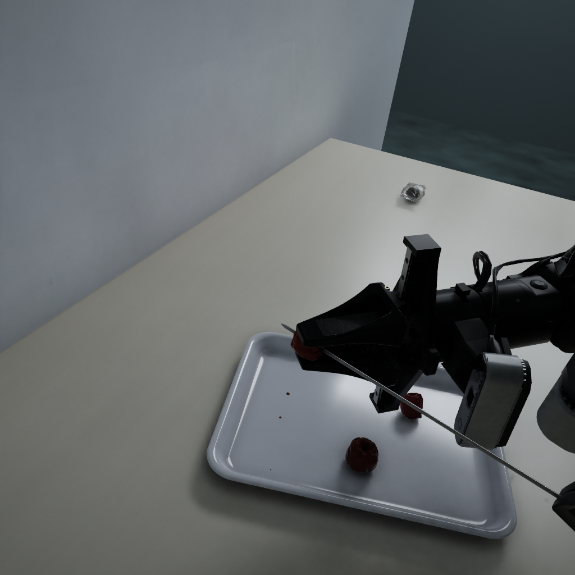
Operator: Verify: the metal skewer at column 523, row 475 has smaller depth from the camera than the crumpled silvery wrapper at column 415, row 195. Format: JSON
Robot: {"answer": true}
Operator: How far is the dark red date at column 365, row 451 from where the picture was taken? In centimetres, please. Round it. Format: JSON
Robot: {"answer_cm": 47}
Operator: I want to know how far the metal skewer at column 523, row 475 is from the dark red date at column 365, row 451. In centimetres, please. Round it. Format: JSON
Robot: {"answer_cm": 16}
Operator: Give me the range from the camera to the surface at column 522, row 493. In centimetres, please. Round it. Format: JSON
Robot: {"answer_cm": 48}
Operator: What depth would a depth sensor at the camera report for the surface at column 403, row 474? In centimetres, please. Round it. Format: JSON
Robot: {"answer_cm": 48}
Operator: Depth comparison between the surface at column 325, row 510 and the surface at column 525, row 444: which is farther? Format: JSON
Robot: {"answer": "surface at column 525, row 444"}
